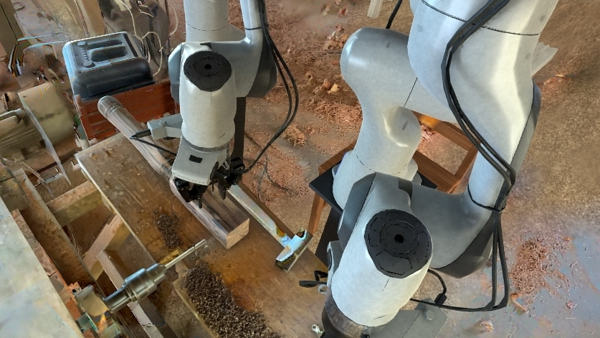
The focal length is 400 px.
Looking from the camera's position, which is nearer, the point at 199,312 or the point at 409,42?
the point at 409,42

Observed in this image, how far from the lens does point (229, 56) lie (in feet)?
2.138

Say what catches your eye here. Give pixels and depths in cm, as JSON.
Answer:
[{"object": "long metal bar", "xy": [288, 257], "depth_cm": 88.3}, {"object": "metal fitting", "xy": [103, 308], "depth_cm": 72.7}]

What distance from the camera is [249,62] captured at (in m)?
0.659

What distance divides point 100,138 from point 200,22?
3.011 feet

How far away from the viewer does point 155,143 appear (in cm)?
99.9

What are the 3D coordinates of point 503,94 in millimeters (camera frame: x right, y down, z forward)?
(183, -67, 369)

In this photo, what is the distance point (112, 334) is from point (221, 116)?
47.0 centimetres

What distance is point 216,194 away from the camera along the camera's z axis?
36.17 inches

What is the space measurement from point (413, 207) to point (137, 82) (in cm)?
141.1

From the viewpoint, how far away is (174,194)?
97.3cm

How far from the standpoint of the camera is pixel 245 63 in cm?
65.7

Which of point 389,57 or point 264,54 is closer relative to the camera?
point 389,57

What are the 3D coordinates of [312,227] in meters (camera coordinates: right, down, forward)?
(0.053, 0.262, 1.808)

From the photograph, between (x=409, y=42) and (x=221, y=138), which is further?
(x=221, y=138)

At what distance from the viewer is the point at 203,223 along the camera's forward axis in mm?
924

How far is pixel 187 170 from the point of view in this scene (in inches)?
25.30

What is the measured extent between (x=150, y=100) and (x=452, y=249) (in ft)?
4.697
